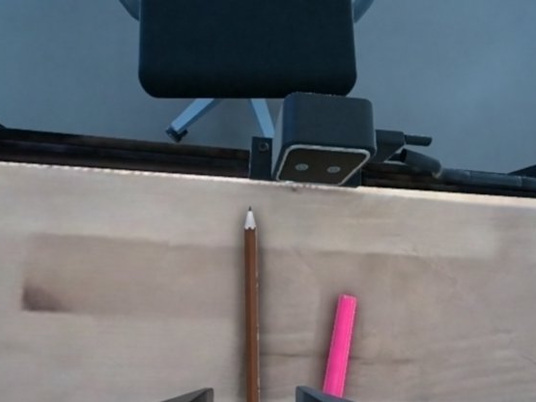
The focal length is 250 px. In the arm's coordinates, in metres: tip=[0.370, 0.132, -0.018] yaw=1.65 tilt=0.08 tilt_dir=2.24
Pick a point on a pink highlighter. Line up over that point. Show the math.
Pink highlighter: pixel (335, 358)
Going straight down, the gripper lands at: (250, 356)
Gap right in the picture ≈ 0.051 m
Gap up in the picture ≈ -0.002 m
Picture right, in the arm's axes = (cos(yaw), sin(yaw)) = (cos(1.65), sin(1.65)) = (-0.079, 0.997)
Picture up, in the arm's axes = (-sin(yaw), cos(yaw)) = (-0.997, -0.079)
Move = gap right × picture right + gap up × picture up = 0.051 × (-0.079, 0.997) + (-0.002) × (-0.997, -0.079) = (-0.002, 0.051) m
Target = tip + move = (0.370, 0.132) + (-0.002, 0.051) = (0.368, 0.183) m
Length of the move = √((-0.002)² + 0.051²) = 0.051 m
Lined up before the move (within 0.02 m)? 0.051 ≥ 0.02, so no
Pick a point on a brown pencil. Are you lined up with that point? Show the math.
Brown pencil: pixel (250, 376)
Going straight down, the gripper lands at: (250, 356)
Gap right in the picture ≈ 0.000 m
Gap up in the picture ≈ -0.011 m
Picture right, in the arm's axes = (cos(yaw), sin(yaw)) = (cos(1.65), sin(1.65)) = (-0.079, 0.997)
Picture up, in the arm's axes = (-sin(yaw), cos(yaw)) = (-0.997, -0.079)
Move = gap right × picture right + gap up × picture up = 0.000 × (-0.079, 0.997) + (-0.011) × (-0.997, -0.079) = (0.011, 0.001) m
Target = tip + move = (0.370, 0.132) + (0.011, 0.001) = (0.381, 0.133) m
Length of the move = √(0.011² + 0.001²) = 0.011 m
Lined up (within 0.02 m)? 0.011 < 0.02, so yes
